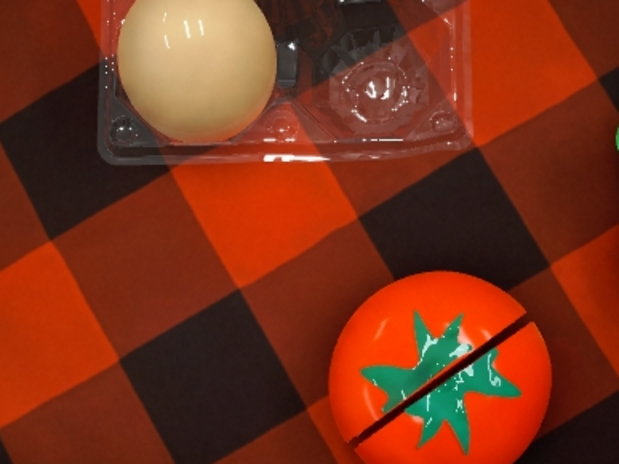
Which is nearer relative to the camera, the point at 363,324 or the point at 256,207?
the point at 363,324

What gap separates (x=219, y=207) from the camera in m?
0.684

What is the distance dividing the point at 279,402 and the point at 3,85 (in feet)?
0.419

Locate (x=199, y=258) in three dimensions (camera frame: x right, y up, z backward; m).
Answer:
(-0.032, -0.008, -0.681)

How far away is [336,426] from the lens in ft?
2.186

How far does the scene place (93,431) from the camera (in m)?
0.671

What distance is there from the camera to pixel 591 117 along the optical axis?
0.682 metres

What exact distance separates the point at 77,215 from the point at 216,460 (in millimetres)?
84

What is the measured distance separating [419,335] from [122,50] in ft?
0.374

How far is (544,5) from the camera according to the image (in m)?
0.691

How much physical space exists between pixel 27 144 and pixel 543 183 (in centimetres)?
15.3

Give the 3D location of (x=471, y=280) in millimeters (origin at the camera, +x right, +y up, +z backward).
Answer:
(44, -13, -634)

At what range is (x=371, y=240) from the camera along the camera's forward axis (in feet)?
2.225

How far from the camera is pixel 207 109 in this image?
2.103 feet

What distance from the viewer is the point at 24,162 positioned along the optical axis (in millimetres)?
692
